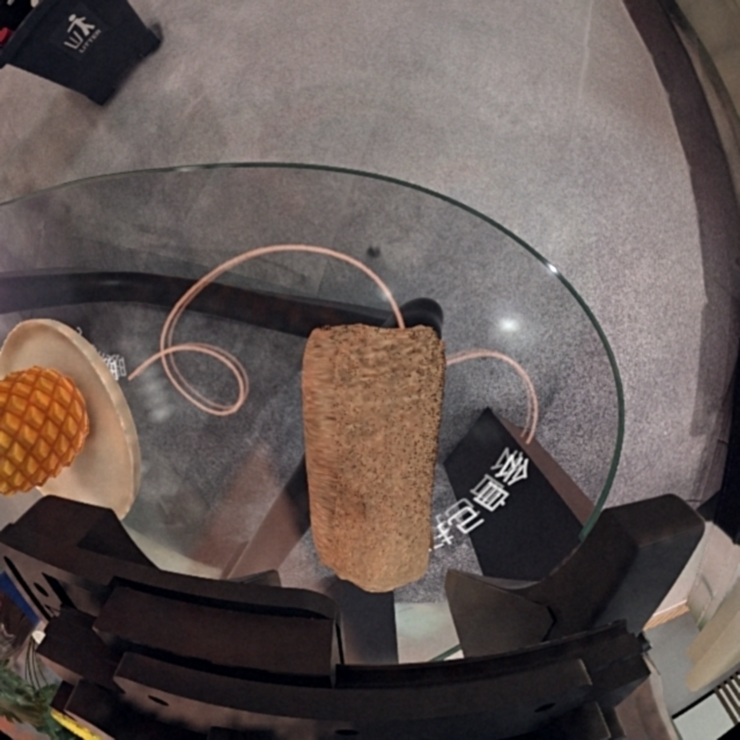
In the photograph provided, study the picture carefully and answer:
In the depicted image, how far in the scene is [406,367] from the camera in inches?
7.33

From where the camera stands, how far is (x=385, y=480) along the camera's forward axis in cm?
19.9

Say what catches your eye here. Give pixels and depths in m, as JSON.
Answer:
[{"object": "brown rounded block", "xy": [357, 377], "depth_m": 0.185}]

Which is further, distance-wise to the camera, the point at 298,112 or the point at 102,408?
the point at 298,112

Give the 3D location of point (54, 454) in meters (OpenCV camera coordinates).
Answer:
(-0.231, 0.062, 0.194)

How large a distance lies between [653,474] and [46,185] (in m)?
1.617

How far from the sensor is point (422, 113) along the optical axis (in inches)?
20.39

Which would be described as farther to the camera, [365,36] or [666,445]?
[666,445]

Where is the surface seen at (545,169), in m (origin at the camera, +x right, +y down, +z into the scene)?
(0.314, -0.360, 0.538)

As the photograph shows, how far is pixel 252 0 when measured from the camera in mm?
438

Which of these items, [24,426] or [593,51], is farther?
[593,51]

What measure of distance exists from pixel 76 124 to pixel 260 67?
0.450 m

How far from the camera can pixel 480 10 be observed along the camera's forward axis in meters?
0.446

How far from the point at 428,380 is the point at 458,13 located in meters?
0.750

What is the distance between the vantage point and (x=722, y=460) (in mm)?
703

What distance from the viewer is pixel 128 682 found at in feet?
0.070

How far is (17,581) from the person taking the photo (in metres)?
0.035

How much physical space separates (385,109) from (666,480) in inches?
42.11
